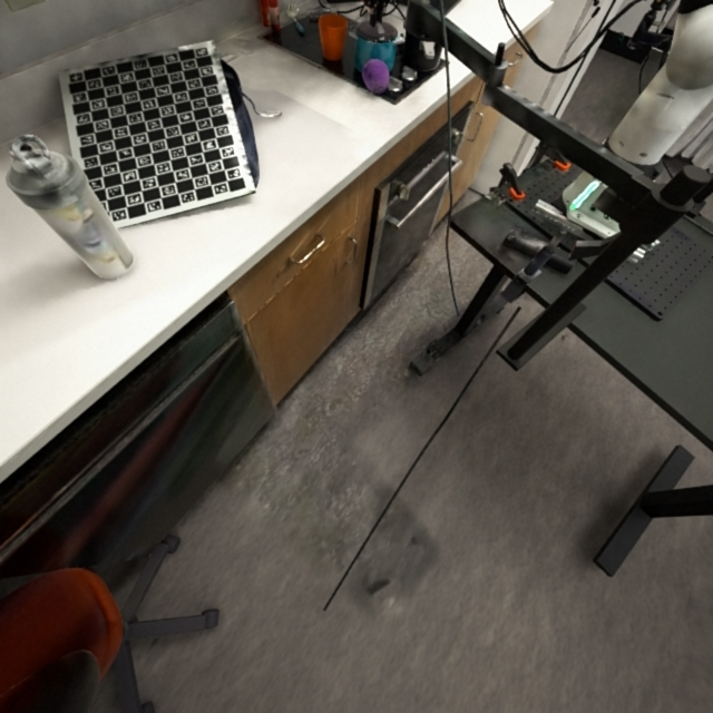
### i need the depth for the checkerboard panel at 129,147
71.6 centimetres

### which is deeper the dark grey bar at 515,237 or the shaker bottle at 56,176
the dark grey bar

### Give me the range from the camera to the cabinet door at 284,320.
99.1 centimetres

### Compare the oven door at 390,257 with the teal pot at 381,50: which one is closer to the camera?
the teal pot

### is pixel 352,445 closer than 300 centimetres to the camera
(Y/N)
Y

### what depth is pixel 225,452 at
113.3 centimetres

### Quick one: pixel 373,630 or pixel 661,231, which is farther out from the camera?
pixel 373,630

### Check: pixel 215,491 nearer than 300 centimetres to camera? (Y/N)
Y

